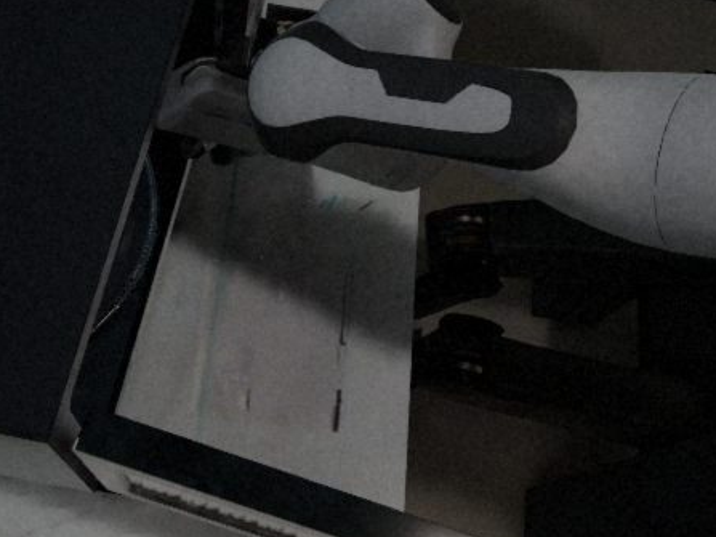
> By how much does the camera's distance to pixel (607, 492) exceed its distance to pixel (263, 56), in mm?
720
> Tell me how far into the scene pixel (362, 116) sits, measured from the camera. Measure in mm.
575
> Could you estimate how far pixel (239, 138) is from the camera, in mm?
810
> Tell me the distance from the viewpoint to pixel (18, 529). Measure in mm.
825
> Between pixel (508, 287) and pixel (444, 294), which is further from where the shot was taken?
pixel (508, 287)
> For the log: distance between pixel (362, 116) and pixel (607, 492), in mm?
969
